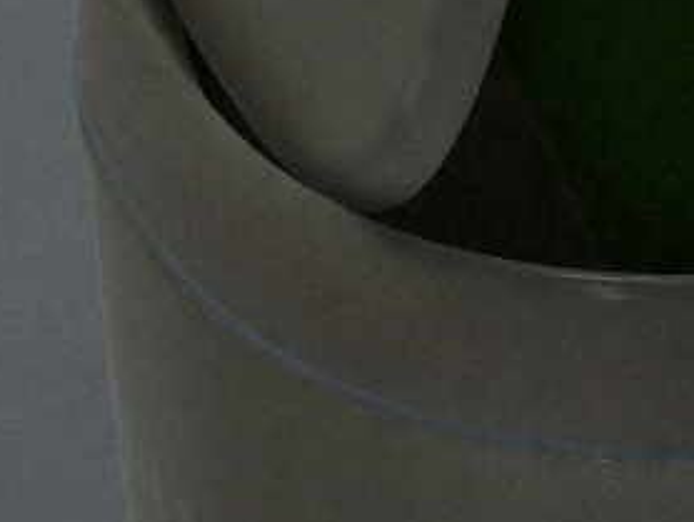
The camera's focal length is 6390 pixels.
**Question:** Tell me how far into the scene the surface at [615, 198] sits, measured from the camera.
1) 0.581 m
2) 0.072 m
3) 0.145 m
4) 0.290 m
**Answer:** 1

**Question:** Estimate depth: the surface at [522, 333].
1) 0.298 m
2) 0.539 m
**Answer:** 2

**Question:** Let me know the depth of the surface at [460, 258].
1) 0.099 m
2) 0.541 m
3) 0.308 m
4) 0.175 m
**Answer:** 2

